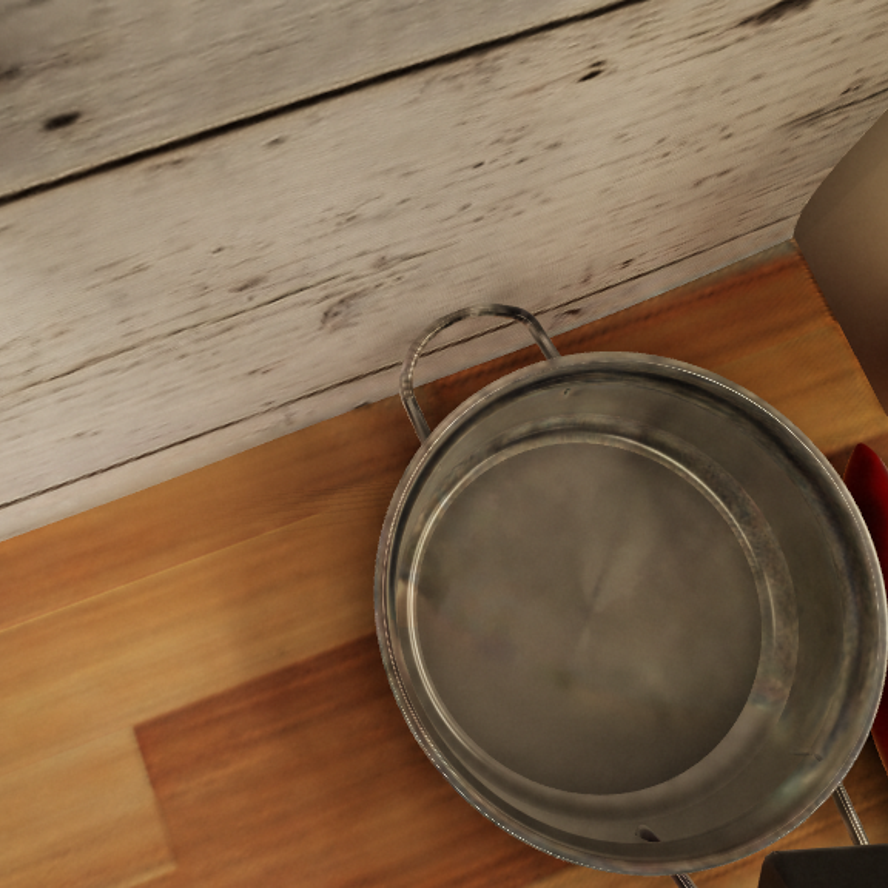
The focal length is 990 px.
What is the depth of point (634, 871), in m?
0.176
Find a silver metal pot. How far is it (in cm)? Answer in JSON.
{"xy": [551, 549], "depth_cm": 22.1}
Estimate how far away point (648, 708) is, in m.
0.213
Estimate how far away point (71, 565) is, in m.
0.218
